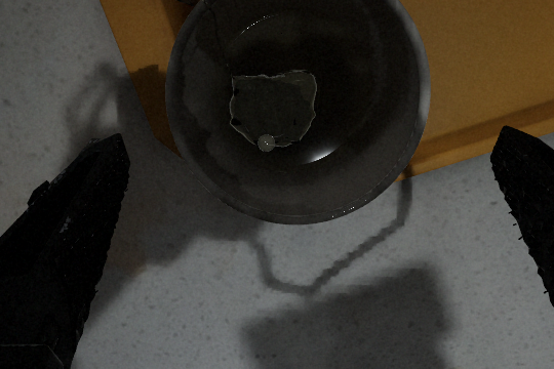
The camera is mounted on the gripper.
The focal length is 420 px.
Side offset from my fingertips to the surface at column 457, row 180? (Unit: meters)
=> Roughly 0.101 meters right for the surface at column 457, row 180.
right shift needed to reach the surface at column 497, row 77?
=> Yes
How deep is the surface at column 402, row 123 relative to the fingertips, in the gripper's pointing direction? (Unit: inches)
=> It's 1.3 inches.
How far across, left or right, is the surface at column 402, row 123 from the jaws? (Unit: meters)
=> 0.039 meters right to line up with the surface at column 402, row 123.
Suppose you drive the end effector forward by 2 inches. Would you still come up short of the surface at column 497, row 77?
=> Yes
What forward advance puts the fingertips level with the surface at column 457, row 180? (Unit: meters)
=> Looks like 0.089 meters.
